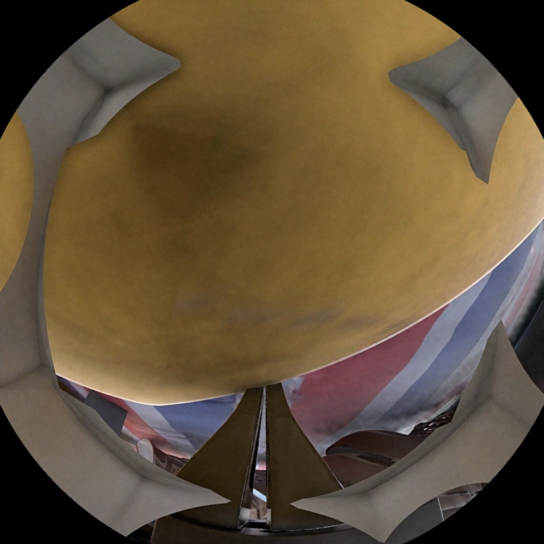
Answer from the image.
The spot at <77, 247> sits 20 millimeters from the camera.
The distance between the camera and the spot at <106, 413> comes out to 139 millimeters.
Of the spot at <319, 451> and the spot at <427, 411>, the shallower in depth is the spot at <427, 411>.
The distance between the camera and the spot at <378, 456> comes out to 165 millimeters.
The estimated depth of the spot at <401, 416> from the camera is 188 millimeters.
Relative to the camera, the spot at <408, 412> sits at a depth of 182 millimeters.
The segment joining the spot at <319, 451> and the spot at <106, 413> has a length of 312 millimeters.
